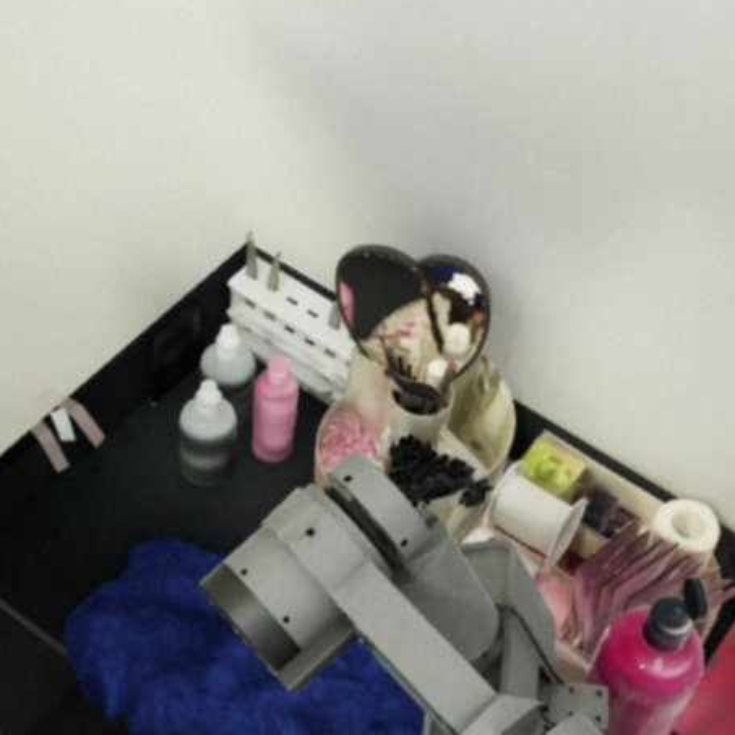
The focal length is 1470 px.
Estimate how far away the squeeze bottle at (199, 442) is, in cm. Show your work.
True size ≈ 4.3 cm
Edge pixels: (180, 442), (234, 442)
Apparent size = 234 − 180 = 54 px
Depth = focal length × true size ÷ apparent size = 1470 × 4.3 ÷ 54 = 117.1 cm
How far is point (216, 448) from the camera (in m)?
1.155
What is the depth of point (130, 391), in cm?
121.3
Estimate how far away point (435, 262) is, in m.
1.032
